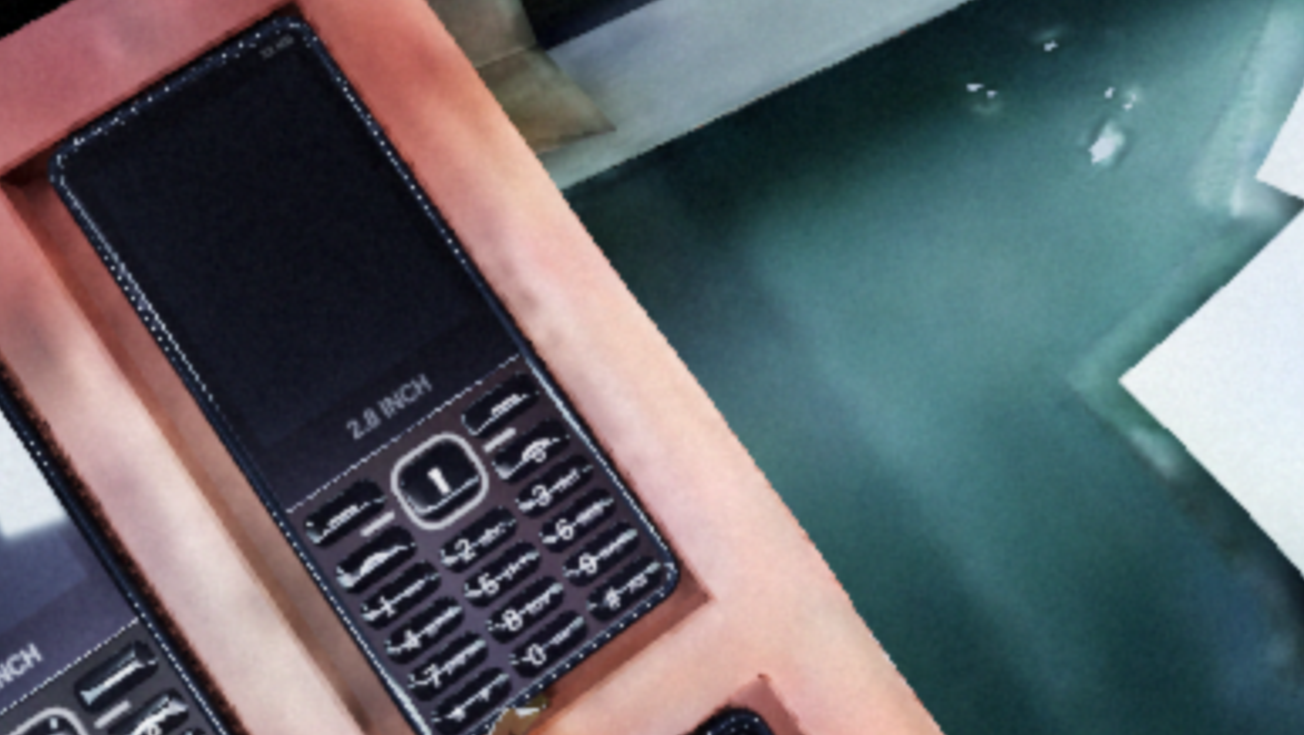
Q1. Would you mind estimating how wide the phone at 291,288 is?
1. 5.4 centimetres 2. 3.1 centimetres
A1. 1

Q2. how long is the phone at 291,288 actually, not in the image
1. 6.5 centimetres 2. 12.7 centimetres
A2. 2

